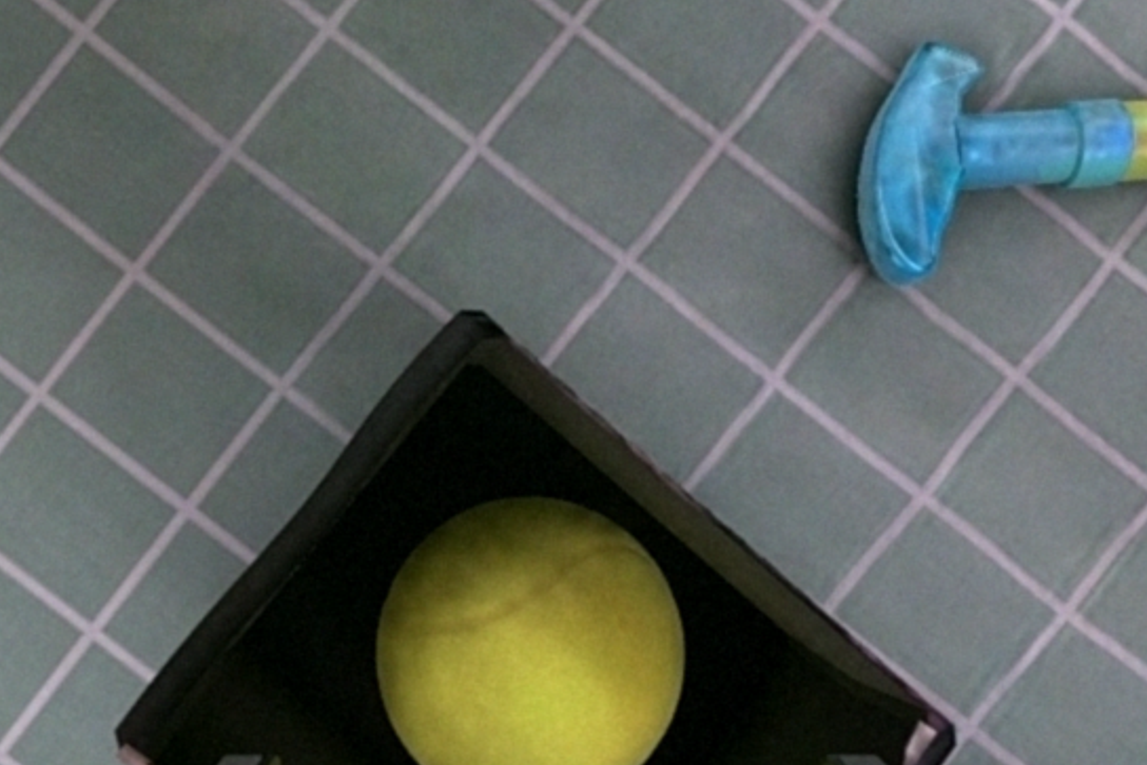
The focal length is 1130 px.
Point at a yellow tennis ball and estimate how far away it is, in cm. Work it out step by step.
Pixel: (519, 631)
Edges: (377, 655), (682, 655)
Apparent size = 682 - 377 = 305 px
True size: about 6.3 cm
Depth = focal length * true size / apparent size = 1130 * 6.3 / 305 = 23.3 cm
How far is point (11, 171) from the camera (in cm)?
28.4
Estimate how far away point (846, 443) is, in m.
0.284
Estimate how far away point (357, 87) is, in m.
0.284
